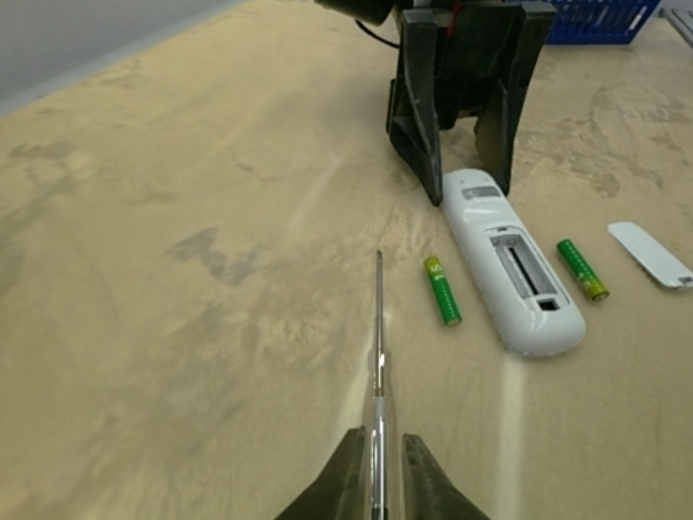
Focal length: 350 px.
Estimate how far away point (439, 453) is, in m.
0.154
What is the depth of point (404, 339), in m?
0.189
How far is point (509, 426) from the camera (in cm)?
16.2
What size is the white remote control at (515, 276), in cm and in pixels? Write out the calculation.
Real size: about 13.7 cm
Opposite edges: (462, 169), (555, 354)
Size in the image = sqrt((555 - 462)^2 + (354 - 169)^2) = 207 px
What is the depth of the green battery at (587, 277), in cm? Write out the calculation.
Real size: about 4.4 cm
Opposite edges: (561, 240), (603, 300)
Size in the image = sqrt((603 - 561)^2 + (300 - 240)^2) = 73 px
Distance from the camera = focal length * real size / size in the image = 350 * 4.4 / 73 = 21.1 cm
